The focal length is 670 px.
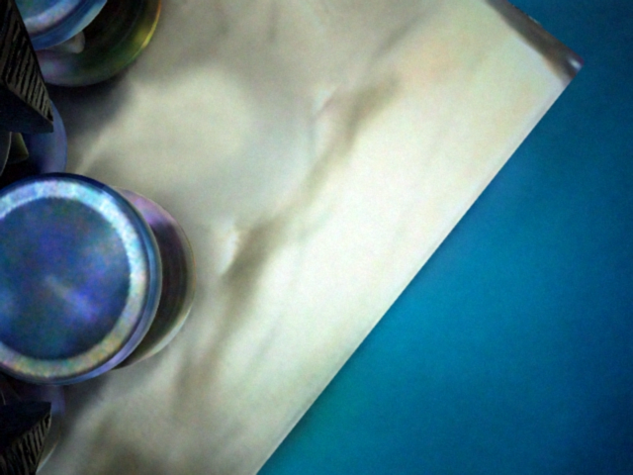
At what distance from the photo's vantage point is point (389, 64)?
9.04 inches

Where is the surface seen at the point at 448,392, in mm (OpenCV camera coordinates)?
(62, 72, 315)

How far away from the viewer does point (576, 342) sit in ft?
1.02

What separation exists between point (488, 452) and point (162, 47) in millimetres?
226

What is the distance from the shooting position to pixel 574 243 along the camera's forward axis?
1.023 ft

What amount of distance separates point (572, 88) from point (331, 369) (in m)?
0.18

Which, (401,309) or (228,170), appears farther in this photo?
(401,309)

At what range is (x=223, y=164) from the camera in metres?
0.23

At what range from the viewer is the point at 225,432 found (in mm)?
231

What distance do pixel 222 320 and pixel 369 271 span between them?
0.05 m

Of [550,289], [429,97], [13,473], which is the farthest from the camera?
[550,289]

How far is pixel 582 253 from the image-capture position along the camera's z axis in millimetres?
311

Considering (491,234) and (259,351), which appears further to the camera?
(491,234)

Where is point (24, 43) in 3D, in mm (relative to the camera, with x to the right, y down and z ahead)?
(-69, -46, 159)

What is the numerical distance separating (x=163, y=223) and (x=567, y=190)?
191 mm

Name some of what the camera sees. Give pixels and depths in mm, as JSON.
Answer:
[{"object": "spool-shaped cylinder", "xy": [79, 322], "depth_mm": 192}]

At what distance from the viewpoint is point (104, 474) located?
0.765ft

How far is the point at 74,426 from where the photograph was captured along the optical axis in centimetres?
23.5
